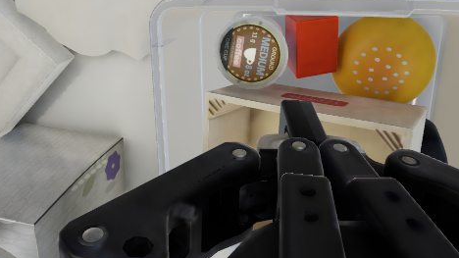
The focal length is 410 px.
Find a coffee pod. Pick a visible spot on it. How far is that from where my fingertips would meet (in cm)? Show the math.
Where the fingertips would meet: pixel (293, 119), depth ≈ 16.9 cm
Coffee pod: pixel (245, 48), depth ≈ 27.7 cm
Ahead = object depth − fingertip depth = 27.7 − 16.9 = 10.8 cm
Right of the fingertips ≈ -1.4 cm
Down from the fingertips ≈ -4.0 cm
Straight-line distance = √(ahead² + right² + down²) = √(10.8² + (-1.4)² + (-4.0)²) = 11.6 cm
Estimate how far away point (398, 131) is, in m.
0.21
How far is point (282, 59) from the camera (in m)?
0.27
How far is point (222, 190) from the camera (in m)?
0.12
